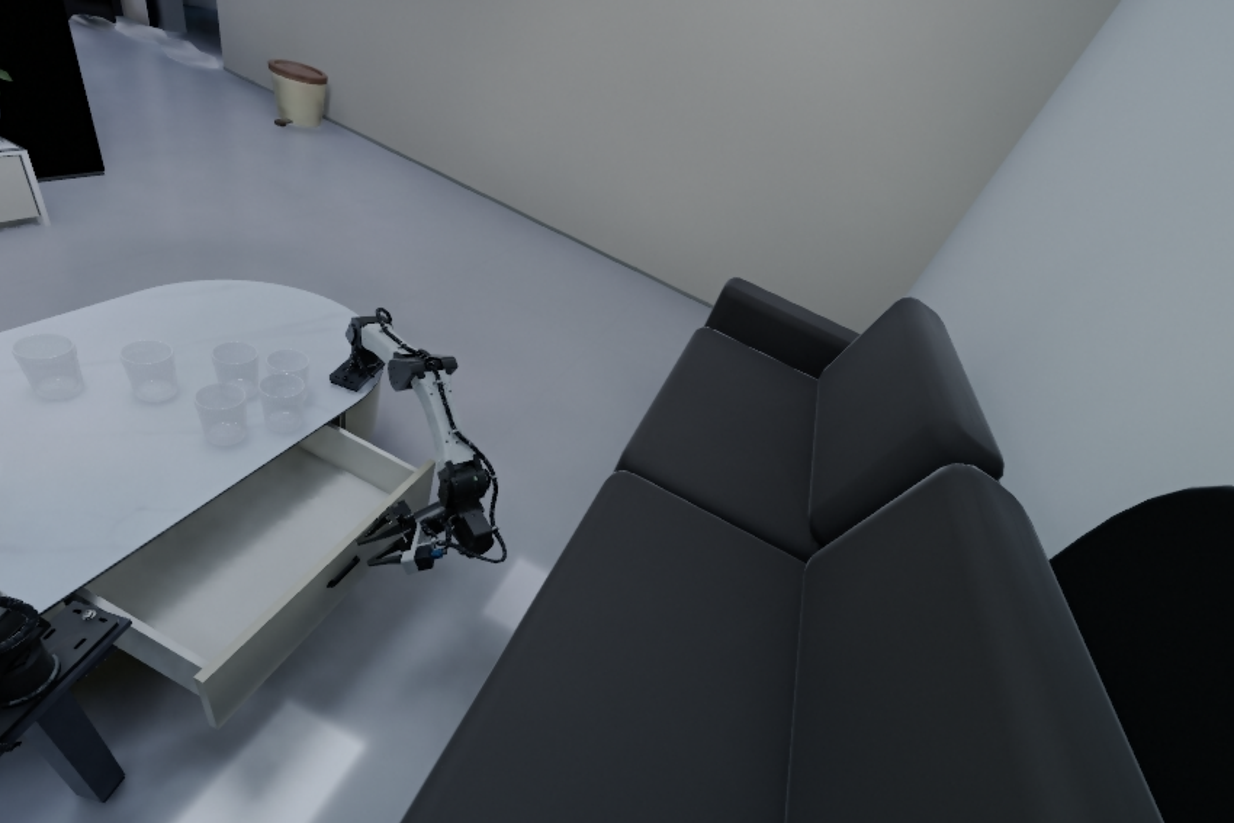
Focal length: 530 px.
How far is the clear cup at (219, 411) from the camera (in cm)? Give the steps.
Physical size ≈ 11.8 cm
Edge pixels: (219, 383), (219, 445)
Apparent size = 445 - 383 = 62 px
Distance from the camera = focal length × physical size / apparent size = 530 × 11.8 / 62 = 100.9 cm
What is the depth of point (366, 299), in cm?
219.1
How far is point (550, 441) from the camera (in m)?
1.895
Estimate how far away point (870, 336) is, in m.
1.725
